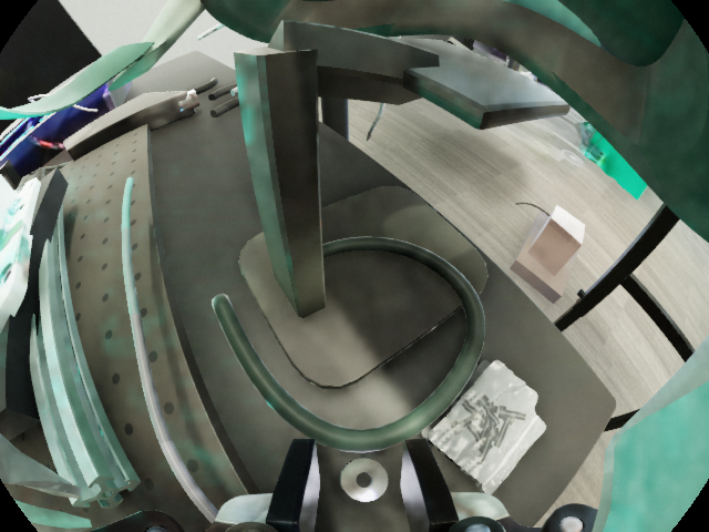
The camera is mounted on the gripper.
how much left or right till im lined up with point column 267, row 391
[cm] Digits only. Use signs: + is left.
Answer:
+3.6
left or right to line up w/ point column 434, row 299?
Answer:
right
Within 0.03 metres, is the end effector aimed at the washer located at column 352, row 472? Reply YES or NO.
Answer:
YES
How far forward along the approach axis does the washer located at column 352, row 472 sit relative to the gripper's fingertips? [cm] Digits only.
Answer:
1.1
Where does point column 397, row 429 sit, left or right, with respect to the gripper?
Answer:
right
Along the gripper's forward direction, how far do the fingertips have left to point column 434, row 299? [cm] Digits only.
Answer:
4.9
